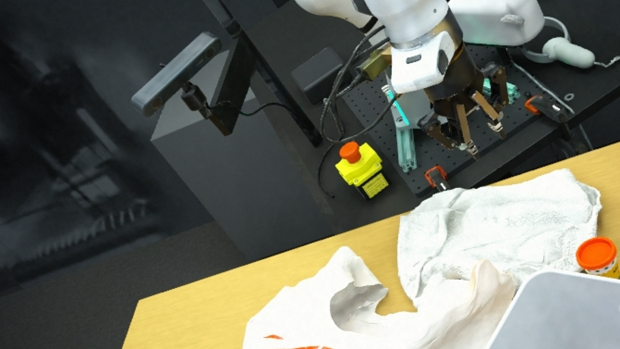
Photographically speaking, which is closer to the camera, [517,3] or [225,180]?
[517,3]

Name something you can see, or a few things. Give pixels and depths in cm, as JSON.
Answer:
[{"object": "controller", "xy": [554, 47], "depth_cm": 155.6}, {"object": "stop button", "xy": [363, 164], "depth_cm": 154.4}]

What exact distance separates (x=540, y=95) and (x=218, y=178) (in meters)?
1.635

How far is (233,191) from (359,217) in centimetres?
148.7

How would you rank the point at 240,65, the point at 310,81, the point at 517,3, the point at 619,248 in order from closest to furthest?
the point at 619,248, the point at 517,3, the point at 240,65, the point at 310,81

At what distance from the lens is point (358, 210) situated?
157.2 centimetres

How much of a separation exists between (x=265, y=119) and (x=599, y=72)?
1443 millimetres

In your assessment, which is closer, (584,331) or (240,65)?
(584,331)

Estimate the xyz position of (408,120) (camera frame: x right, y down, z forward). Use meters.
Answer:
(0.184, -0.100, 1.585)

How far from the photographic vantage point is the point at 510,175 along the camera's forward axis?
173.0 cm

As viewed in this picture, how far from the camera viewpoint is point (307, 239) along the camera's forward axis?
10.210 ft

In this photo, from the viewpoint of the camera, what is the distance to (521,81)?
1569mm

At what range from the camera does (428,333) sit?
1.041 m

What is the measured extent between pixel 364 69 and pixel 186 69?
33.3cm

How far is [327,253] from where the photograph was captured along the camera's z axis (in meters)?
1.459

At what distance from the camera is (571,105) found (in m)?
1.470

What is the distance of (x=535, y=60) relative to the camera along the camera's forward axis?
158.2 cm

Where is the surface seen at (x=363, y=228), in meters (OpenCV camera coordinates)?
(0.092, 0.092, 1.458)
